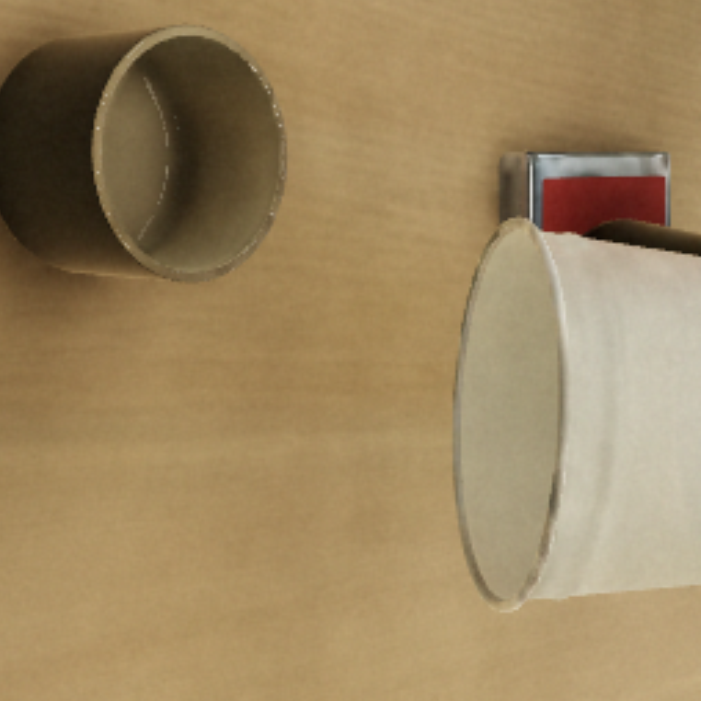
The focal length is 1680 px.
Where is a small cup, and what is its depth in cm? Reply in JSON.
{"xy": [161, 194], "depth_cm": 40.5}
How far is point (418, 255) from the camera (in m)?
0.490
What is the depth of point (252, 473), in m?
0.441
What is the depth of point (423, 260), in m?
0.492
